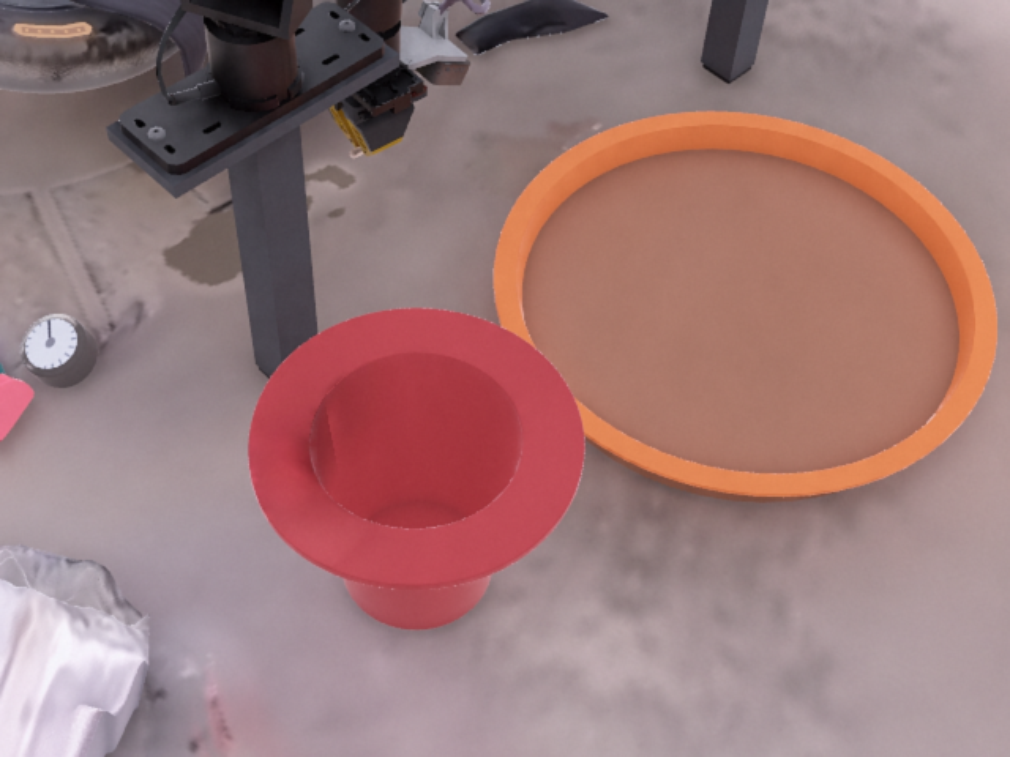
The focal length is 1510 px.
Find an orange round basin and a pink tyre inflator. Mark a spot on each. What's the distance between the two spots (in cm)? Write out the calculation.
Orange round basin: at (668, 325), depth ~ 139.2 cm
Pink tyre inflator: at (52, 341), depth ~ 133.9 cm
Gap across the image ~ 55.3 cm
Depth gap = 139.2 - 133.9 = 5.3 cm
Straight-line distance = sqrt(gap across the image**2 + depth gap**2) = sqrt(55.3**2 + 5.3**2) = 55.6 cm
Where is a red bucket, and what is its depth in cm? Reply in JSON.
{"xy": [393, 503], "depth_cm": 128.7}
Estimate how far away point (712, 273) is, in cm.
143.3
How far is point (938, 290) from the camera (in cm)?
143.2
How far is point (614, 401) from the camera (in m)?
1.336
